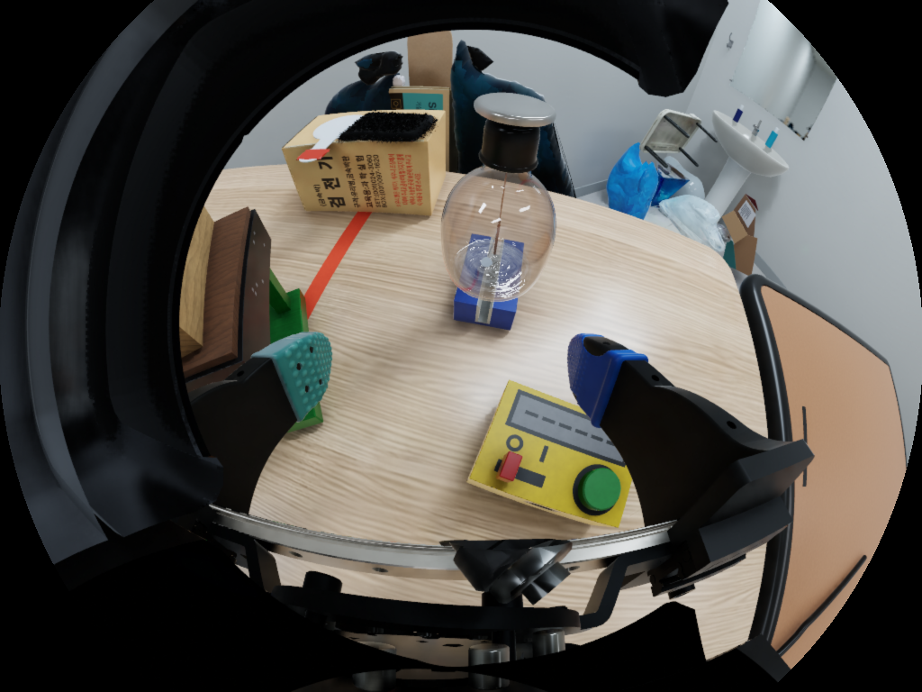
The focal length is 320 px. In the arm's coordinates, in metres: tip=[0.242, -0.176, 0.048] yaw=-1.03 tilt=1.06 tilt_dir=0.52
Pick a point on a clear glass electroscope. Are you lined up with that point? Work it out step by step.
Clear glass electroscope: pixel (479, 233)
Going straight down, the gripper lands at: (449, 424)
Gap right in the image ≈ 0.017 m
Gap up in the image ≈ 0.096 m
Image right, in the arm's axes = (cos(yaw), sin(yaw)) = (cos(-1.03), sin(-1.03)) = (0.515, -0.857)
Image up, in the arm's axes = (-sin(yaw), cos(yaw)) = (0.857, 0.515)
Move = gap right × image right + gap up × image up = 0.017 × (0.515, -0.857) + 0.096 × (0.857, 0.515) = (0.091, 0.035) m
Target = tip + move = (0.242, -0.176) + (0.091, 0.035) = (0.333, -0.141) m
Length of the move = √(0.091² + 0.035²) = 0.097 m
Lined up (within 0.02 m)? 0.097 ≥ 0.02, so no
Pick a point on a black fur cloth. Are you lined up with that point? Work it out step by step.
Black fur cloth: pixel (386, 124)
Going straight down, the gripper lands at: (449, 424)
Gap right in the image ≈ -0.071 m
Gap up in the image ≈ 0.259 m
Image right, in the arm's axes = (cos(yaw), sin(yaw)) = (cos(-1.03), sin(-1.03)) = (0.515, -0.857)
Image up, in the arm's axes = (-sin(yaw), cos(yaw)) = (0.857, 0.515)
Move = gap right × image right + gap up × image up = -0.071 × (0.515, -0.857) + 0.259 × (0.857, 0.515) = (0.185, 0.194) m
Target = tip + move = (0.242, -0.176) + (0.185, 0.194) = (0.427, 0.018) m
Length of the move = √(0.185² + 0.194²) = 0.268 m
Lined up (within 0.02 m)? 0.268 ≥ 0.02, so no
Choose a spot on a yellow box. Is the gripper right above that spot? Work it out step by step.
Yellow box: pixel (580, 467)
Going straight down, the gripper lands at: (449, 424)
Gap right in the image ≈ 0.083 m
Gap up in the image ≈ -0.041 m
Image right, in the arm's axes = (cos(yaw), sin(yaw)) = (cos(-1.03), sin(-1.03)) = (0.515, -0.857)
Image up, in the arm's axes = (-sin(yaw), cos(yaw)) = (0.857, 0.515)
Move = gap right × image right + gap up × image up = 0.083 × (0.515, -0.857) + (-0.041) × (0.857, 0.515) = (0.008, -0.092) m
Target = tip + move = (0.242, -0.176) + (0.008, -0.092) = (0.250, -0.268) m
Length of the move = √(0.008² + (-0.092)²) = 0.092 m
Lined up (within 0.02 m)? 0.092 ≥ 0.02, so no
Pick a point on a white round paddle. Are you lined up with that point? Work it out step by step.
White round paddle: pixel (327, 139)
Going straight down, the gripper lands at: (449, 424)
Gap right in the image ≈ -0.137 m
Gap up in the image ≈ 0.259 m
Image right, in the arm's axes = (cos(yaw), sin(yaw)) = (cos(-1.03), sin(-1.03)) = (0.515, -0.857)
Image up, in the arm's axes = (-sin(yaw), cos(yaw)) = (0.857, 0.515)
Move = gap right × image right + gap up × image up = -0.137 × (0.515, -0.857) + 0.259 × (0.857, 0.515) = (0.151, 0.251) m
Target = tip + move = (0.242, -0.176) + (0.151, 0.251) = (0.393, 0.075) m
Length of the move = √(0.151² + 0.251²) = 0.293 m
Lined up (within 0.02 m)? 0.293 ≥ 0.02, so no
